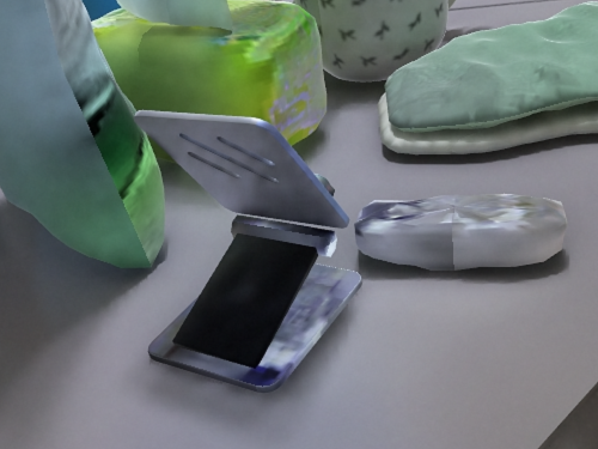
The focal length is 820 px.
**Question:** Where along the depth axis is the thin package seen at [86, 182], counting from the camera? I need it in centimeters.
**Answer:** Roughly 31.2cm from the viewpoint.

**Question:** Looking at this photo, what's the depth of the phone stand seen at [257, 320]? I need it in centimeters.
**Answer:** I'd say 28.1cm.

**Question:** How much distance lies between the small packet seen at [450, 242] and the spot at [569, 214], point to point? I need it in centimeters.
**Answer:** About 5.8cm apart.

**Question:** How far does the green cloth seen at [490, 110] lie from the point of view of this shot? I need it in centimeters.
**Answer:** The depth is 36.8cm.

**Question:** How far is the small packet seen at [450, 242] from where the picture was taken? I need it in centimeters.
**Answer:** Depth: 29.9cm.

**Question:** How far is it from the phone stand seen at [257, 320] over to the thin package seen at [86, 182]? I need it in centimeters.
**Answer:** Roughly 8.9cm.

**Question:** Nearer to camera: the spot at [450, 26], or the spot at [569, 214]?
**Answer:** The closer one is the spot at [569, 214].

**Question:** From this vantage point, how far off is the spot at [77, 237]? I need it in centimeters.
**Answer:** Depth: 32.7cm.

